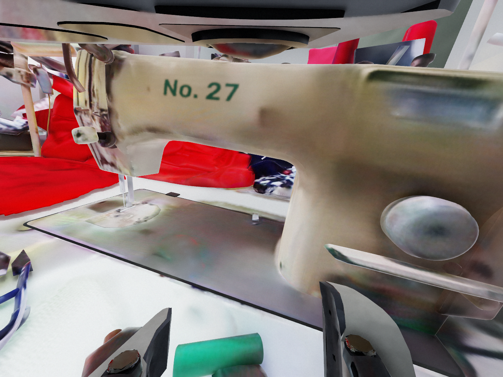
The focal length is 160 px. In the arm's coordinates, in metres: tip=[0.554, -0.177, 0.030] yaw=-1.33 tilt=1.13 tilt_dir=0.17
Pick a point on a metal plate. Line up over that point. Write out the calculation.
Metal plate: at (103, 206)
Going straight down, the gripper lands at: (241, 341)
Offset right in the image ≈ -0.248 m
Offset up in the image ≈ 0.178 m
Image right, in the arm's axes = (cos(yaw), sin(yaw)) = (cos(-1.33), sin(-1.33)) = (0.238, -0.971)
Image up, in the arm's axes = (-sin(yaw), cos(yaw)) = (0.971, 0.238)
Move = offset right × image right + offset up × image up = -0.248 × (0.238, -0.971) + 0.178 × (0.971, 0.238) = (0.114, 0.283) m
Target = tip + move = (0.554, -0.177) + (0.114, 0.283) = (0.668, 0.106) m
Distance to move = √(0.114² + 0.283²) = 0.305 m
Lined up to begin with (within 0.02 m)? 0.305 ≥ 0.02, so no
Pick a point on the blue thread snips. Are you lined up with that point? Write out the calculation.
Blue thread snips: at (22, 311)
Going straight down, the gripper lands at: (241, 341)
Offset right in the image ≈ -0.155 m
Offset up in the image ≈ 0.009 m
Image right, in the arm's axes = (cos(yaw), sin(yaw)) = (cos(-1.33), sin(-1.33)) = (0.238, -0.971)
Image up, in the arm's axes = (-sin(yaw), cos(yaw)) = (0.971, 0.238)
Move = offset right × image right + offset up × image up = -0.155 × (0.238, -0.971) + 0.009 × (0.971, 0.238) = (-0.028, 0.153) m
Target = tip + move = (0.554, -0.177) + (-0.028, 0.153) = (0.526, -0.024) m
Distance to move = √((-0.028)² + 0.153²) = 0.156 m
Lined up (within 0.02 m)? 0.156 ≥ 0.02, so no
